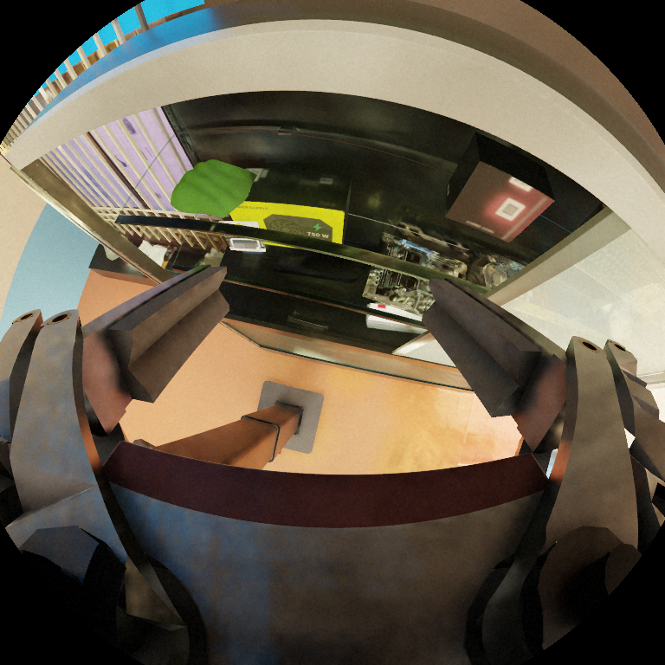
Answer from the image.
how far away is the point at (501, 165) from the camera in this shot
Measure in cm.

24.5

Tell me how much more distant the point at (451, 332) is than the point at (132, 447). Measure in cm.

6.7

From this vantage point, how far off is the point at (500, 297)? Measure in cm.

28.3

